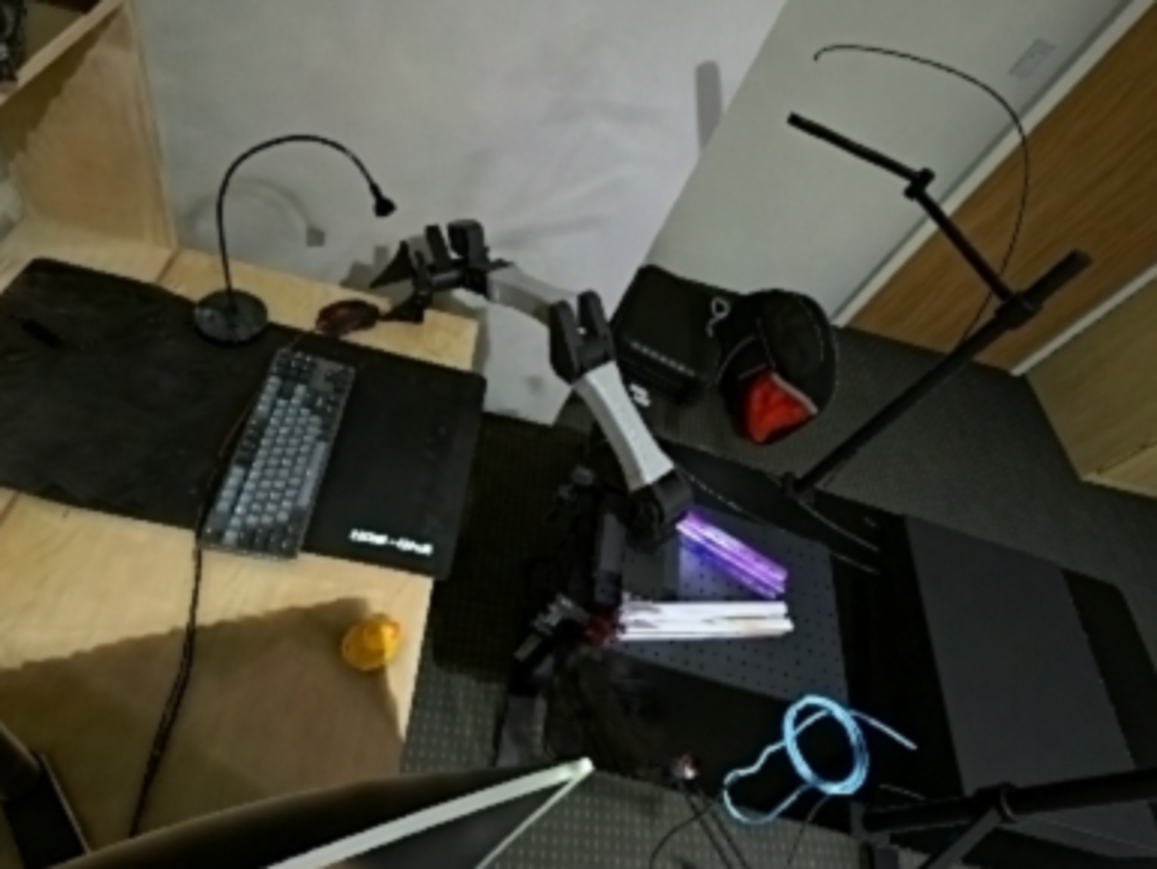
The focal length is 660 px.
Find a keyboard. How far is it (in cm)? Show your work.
Position in the image: (271, 470)
Opposite edges: (237, 445), (324, 472)
Apparent span = √((324 − 237)² + (472 − 445)²) = 91 px
Actual span ≈ 13.3 cm
Depth = focal length × actual span / apparent span = 660 × 13.3 / 91 = 96.5 cm
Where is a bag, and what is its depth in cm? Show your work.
Position in the image: (773, 350)
Opposite edges: (764, 289), (789, 438)
Apparent span = √((789 − 764)² + (438 − 289)²) = 151 px
Actual span ≈ 53.3 cm
Depth = focal length × actual span / apparent span = 660 × 53.3 / 151 = 233.0 cm
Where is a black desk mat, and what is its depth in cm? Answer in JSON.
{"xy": [139, 407], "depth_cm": 102.7}
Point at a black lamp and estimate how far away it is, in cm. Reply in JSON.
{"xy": [214, 314], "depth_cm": 114.8}
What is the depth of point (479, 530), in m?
1.898
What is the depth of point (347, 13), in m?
1.229
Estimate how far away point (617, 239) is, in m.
1.595
